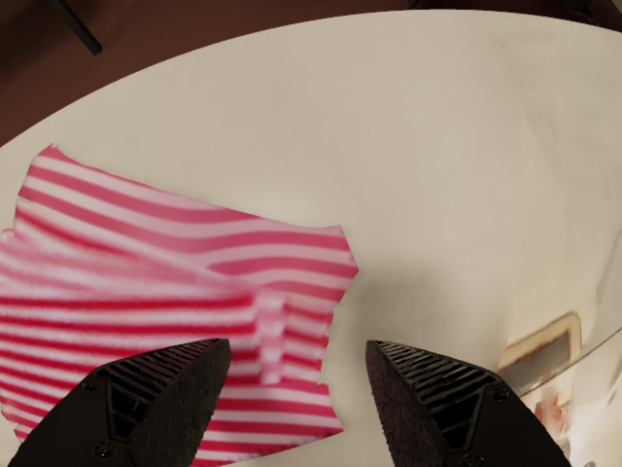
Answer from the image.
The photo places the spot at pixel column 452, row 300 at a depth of 14 cm.
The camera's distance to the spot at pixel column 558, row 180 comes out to 15 cm.
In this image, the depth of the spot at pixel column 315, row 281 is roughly 14 cm.
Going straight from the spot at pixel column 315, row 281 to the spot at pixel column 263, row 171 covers 6 cm.
